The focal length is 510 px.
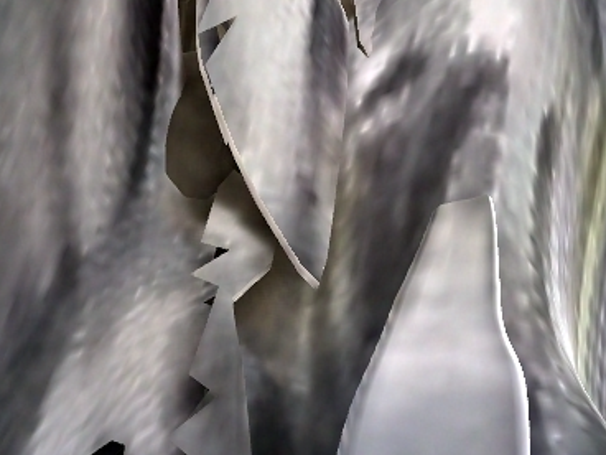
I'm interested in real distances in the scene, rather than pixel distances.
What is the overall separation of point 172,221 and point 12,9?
0.067m

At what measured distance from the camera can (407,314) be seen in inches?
3.36

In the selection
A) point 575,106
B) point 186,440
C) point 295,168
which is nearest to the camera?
point 186,440

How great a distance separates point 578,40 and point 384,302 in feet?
0.306

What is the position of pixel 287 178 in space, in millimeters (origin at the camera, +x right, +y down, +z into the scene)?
(-4, -11, 112)

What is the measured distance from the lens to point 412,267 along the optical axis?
101 mm

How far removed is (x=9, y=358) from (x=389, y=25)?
0.126 metres

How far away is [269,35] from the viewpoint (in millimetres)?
120

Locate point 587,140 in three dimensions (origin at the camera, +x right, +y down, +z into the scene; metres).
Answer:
(0.080, -0.025, 0.147)

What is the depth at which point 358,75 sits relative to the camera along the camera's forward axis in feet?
0.429

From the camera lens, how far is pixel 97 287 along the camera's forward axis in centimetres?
12.7

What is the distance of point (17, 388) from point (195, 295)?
0.048 meters

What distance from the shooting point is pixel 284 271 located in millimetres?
126

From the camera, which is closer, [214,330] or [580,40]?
[214,330]

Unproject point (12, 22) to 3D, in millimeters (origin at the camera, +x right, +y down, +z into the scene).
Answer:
(-74, -52, 125)

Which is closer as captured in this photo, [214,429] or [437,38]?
[214,429]

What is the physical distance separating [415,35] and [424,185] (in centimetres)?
3.9

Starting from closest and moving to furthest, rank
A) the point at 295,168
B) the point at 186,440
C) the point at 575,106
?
the point at 186,440 → the point at 295,168 → the point at 575,106

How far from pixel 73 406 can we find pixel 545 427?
99 mm

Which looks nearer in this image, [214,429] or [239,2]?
[214,429]

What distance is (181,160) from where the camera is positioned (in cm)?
14.5

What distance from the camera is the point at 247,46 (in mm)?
117

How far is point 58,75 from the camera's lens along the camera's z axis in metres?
0.128
